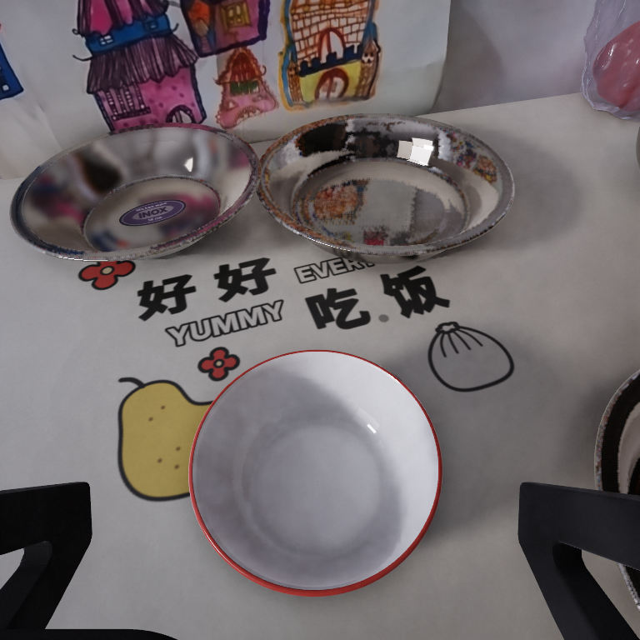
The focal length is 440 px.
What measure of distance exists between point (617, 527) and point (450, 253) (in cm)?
21.1

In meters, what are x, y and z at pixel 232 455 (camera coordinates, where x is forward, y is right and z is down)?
(0.170, -0.034, 0.053)

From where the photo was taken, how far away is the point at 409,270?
255 mm

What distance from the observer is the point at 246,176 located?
10.82 inches

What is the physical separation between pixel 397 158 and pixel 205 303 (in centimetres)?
18.9

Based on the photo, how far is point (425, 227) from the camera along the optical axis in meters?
0.277

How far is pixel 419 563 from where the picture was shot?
0.512 ft

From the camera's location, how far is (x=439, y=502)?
0.170 meters

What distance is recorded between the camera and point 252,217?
0.291 meters

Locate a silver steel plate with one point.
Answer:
(58, 207)

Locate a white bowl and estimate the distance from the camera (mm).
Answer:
[344, 462], 176 mm

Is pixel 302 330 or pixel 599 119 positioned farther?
pixel 599 119

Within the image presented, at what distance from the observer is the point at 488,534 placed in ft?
0.532

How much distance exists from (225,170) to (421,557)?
0.258 m

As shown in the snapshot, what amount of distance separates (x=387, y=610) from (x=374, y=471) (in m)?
0.046

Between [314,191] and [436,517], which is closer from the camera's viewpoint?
[436,517]

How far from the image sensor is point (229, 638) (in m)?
0.143

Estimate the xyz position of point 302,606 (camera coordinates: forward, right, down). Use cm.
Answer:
(14.8, -0.6, 9.8)

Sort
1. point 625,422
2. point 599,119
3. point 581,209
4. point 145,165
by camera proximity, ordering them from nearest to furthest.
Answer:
point 625,422
point 581,209
point 145,165
point 599,119
